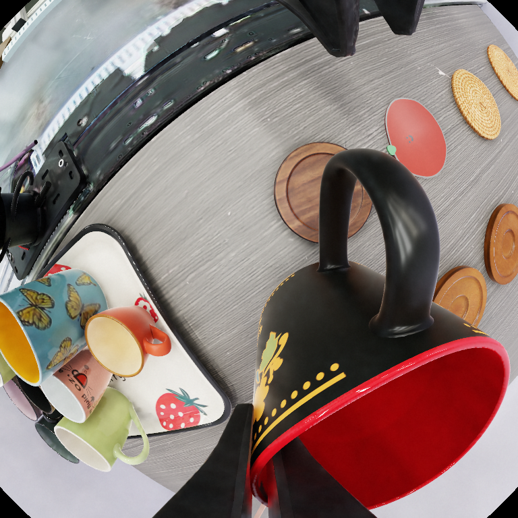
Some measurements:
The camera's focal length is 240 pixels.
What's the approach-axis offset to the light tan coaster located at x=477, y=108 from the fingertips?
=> About 3.4 inches, forward only.
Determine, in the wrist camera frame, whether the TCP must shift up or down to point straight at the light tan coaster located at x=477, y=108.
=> Direction: up.
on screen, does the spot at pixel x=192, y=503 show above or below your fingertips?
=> In the picture, the spot at pixel x=192, y=503 is below the fingertips.
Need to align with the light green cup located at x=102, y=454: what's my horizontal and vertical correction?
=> Move the gripper 6.6 inches left and 5.6 inches down.
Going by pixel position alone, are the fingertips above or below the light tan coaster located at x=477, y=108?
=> The fingertips appear below the light tan coaster located at x=477, y=108 in the photo.
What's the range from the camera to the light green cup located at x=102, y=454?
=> I'd say 6.0 inches.
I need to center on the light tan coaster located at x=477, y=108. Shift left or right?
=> The light tan coaster located at x=477, y=108? right.
